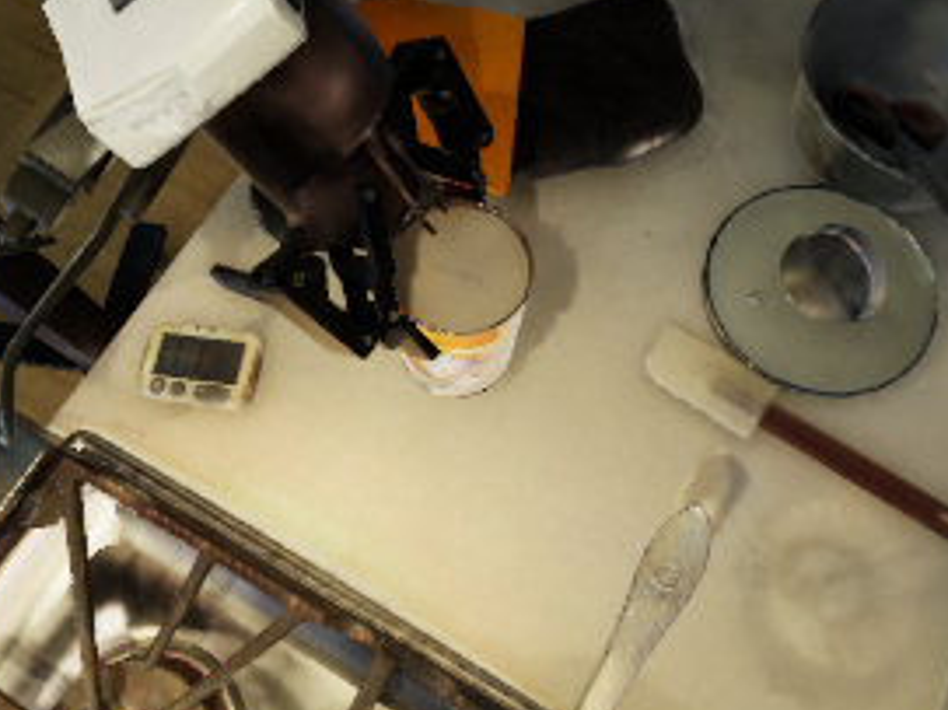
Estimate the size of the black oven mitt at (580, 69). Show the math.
Actual span ≈ 13.6 cm
Edges: (560, 11), (615, 167)
Span in pixels = √((615 - 560)² + (167 - 11)²) = 165 px
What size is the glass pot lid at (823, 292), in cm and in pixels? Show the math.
Actual span ≈ 17.6 cm
Edges: (699, 292), (936, 292)
Span in pixels = 936 - 699 = 237 px
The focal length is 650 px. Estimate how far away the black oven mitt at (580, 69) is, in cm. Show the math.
Distance from the camera = focal length × actual span / span in pixels = 650 × 13.6 / 165 = 53.6 cm
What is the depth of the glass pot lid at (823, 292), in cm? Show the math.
Distance from the camera = focal length × actual span / span in pixels = 650 × 17.6 / 237 = 48.3 cm
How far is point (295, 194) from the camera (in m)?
0.257
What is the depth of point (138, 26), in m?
0.168
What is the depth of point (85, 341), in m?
1.204
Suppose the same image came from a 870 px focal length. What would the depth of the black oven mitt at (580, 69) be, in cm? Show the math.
Distance from the camera = focal length × actual span / span in pixels = 870 × 13.6 / 165 = 71.7 cm
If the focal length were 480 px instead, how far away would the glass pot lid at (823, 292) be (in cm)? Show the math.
Distance from the camera = focal length × actual span / span in pixels = 480 × 17.6 / 237 = 35.6 cm
